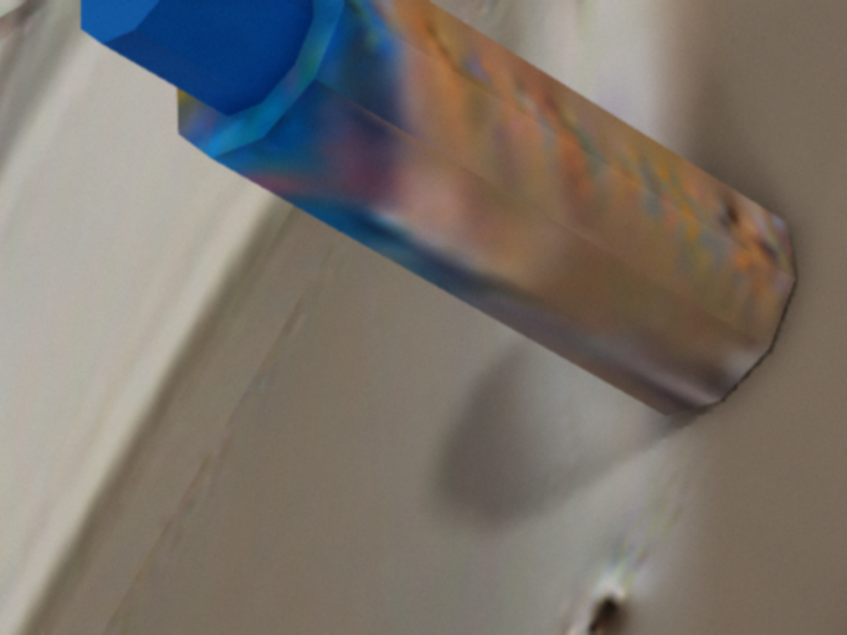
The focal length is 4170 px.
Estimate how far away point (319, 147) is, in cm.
53.8
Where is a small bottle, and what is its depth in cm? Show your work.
Pixel: (583, 274)
Opposite edges: (380, 254), (499, 44)
Span in the image = sqrt((499 - 380)^2 + (254 - 44)^2) = 241 px
Actual span: about 3.2 cm
Depth = focal length * actual span / span in the image = 4170 * 3.2 / 241 = 55.4 cm
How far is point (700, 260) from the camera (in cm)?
57.2
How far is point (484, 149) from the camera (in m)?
0.55
